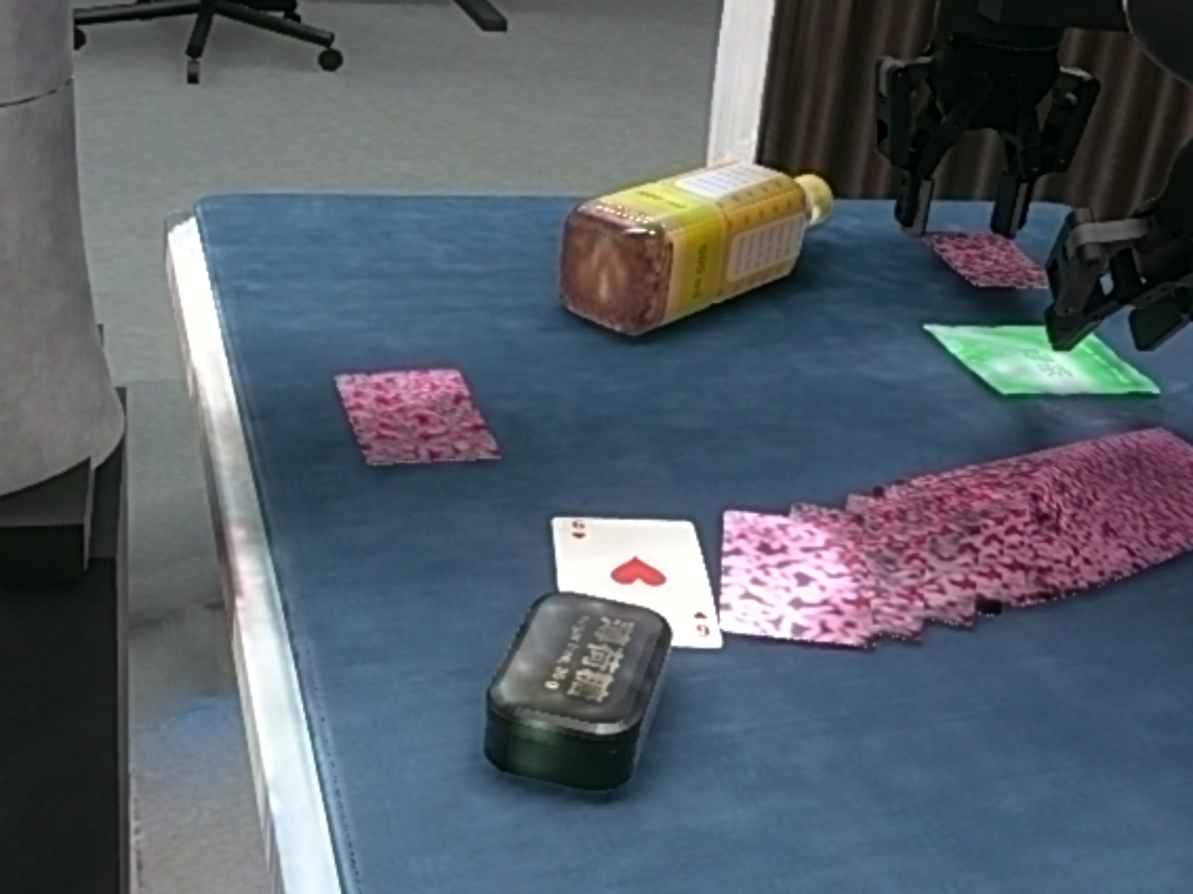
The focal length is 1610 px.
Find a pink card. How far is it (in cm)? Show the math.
Location: (409, 428)
Endpoints: (351, 419), (479, 412)
Span in pixels = sqrt((479 - 351)^2 + (419 - 412)^2) = 128 px
Real span ≈ 5.6 cm
Distance = focal length * real span / span in pixels = 1610 * 5.6 / 128 = 70.4 cm
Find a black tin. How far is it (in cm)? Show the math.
Location: (573, 716)
Endpoints: (496, 673), (656, 708)
Span in pixels = sqrt((656 - 496)^2 + (708 - 673)^2) = 164 px
Real span ≈ 5.2 cm
Distance = focal length * real span / span in pixels = 1610 * 5.2 / 164 = 51.0 cm
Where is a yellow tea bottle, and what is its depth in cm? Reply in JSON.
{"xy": [651, 257], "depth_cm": 79.0}
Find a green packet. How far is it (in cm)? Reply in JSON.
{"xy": [1021, 369], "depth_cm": 83.0}
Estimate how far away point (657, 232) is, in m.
0.793
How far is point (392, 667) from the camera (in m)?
0.533
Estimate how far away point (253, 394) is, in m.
0.702
